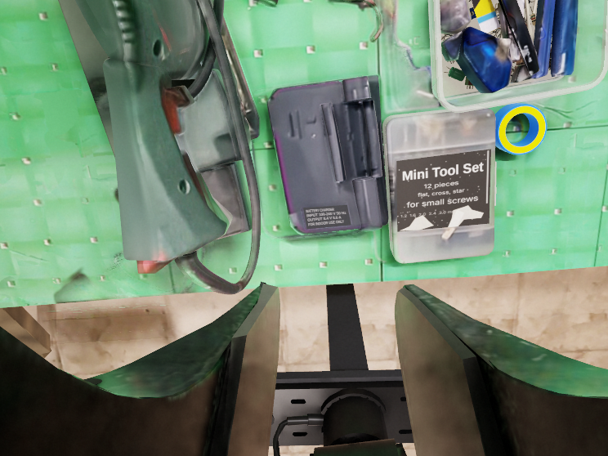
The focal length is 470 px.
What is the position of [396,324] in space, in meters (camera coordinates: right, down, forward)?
(0.026, 0.027, 0.130)

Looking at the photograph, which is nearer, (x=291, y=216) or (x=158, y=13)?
(x=158, y=13)

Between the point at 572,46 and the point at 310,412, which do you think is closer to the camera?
the point at 572,46

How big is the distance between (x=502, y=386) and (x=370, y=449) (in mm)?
345

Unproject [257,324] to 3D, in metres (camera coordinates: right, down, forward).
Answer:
(-0.009, 0.018, 0.087)

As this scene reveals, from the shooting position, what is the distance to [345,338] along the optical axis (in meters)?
0.584

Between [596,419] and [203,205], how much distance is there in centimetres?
30.3

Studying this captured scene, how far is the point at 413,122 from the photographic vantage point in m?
0.375

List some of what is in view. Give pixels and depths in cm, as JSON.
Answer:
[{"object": "battery charger", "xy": [350, 196], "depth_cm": 39.4}]

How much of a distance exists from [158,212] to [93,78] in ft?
0.500

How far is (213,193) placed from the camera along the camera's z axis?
373 millimetres

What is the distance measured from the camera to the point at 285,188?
0.391m

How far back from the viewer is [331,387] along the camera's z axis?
18.56 inches

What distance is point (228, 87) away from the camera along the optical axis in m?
0.326

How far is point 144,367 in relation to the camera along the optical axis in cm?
6.7

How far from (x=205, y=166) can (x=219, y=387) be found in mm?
301

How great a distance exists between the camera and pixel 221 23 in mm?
319
